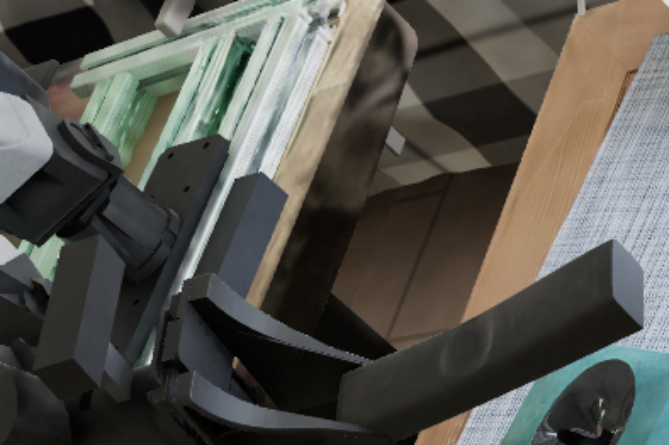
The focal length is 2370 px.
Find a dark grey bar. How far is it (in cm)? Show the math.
Pixel: (472, 371)
Opposite edges: (352, 424), (643, 275)
Apparent span = √((643 − 352)² + (424 − 275)²) = 327 px
True span ≈ 18.1 cm
Depth = focal length × true span ÷ apparent span = 2370 × 18.1 ÷ 327 = 131.2 cm
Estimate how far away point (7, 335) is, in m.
1.333
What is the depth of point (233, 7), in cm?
184.6
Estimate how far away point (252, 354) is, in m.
1.309
